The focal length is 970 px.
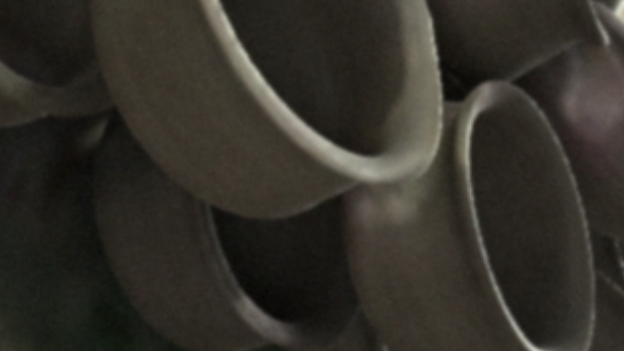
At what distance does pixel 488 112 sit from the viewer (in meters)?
0.609

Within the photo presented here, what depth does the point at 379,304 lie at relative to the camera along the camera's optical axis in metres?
0.550

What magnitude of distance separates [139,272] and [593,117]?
33.6 cm

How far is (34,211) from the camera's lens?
0.554 meters

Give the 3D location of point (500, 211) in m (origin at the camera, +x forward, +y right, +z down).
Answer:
(0.686, 0.128, 0.024)

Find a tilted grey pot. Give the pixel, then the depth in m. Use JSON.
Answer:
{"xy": [254, 56], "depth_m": 0.564}

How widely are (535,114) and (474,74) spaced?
46mm

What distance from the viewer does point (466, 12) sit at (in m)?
0.595

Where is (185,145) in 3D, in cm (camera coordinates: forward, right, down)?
(44.1, -5.8, -1.4)

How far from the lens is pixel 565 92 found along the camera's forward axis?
2.285 ft

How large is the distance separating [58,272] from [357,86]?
204 mm

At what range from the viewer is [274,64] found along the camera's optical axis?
569 mm

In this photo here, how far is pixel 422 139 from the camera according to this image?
49.7cm

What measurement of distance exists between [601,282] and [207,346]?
39.6cm

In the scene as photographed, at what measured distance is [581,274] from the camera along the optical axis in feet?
2.122
